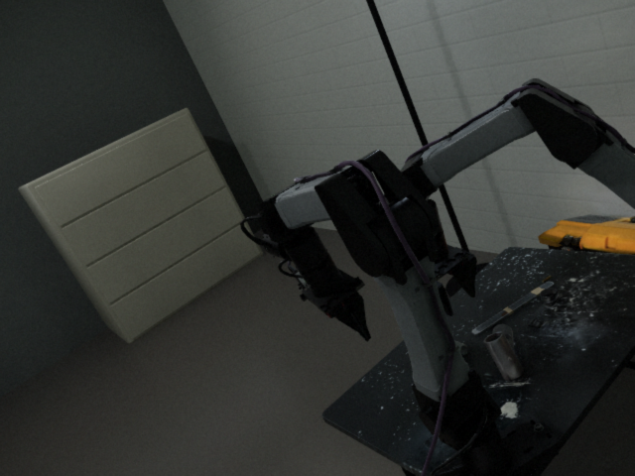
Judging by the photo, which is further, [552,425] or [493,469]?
[552,425]

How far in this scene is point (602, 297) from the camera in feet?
3.284

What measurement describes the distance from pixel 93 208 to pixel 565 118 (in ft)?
6.957

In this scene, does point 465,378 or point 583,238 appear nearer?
point 465,378

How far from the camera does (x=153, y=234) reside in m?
2.557

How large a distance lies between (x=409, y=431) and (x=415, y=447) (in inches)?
1.55

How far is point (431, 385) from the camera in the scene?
69.7 centimetres

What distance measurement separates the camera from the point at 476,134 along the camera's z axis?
833 millimetres

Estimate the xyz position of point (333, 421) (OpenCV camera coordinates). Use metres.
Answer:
(0.030, 0.339, 1.012)

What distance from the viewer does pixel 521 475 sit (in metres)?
0.737

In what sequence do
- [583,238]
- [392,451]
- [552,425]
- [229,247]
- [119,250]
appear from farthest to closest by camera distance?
1. [229,247]
2. [119,250]
3. [583,238]
4. [392,451]
5. [552,425]

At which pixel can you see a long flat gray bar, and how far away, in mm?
[474, 331], 1067 mm

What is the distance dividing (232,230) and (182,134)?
529mm

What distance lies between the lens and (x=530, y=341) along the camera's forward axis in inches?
38.51

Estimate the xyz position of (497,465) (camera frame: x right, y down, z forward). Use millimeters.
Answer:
(237, 300, 724)

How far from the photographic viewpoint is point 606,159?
2.525 ft

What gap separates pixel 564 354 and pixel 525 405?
12.6 centimetres

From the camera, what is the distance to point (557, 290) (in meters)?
1.061
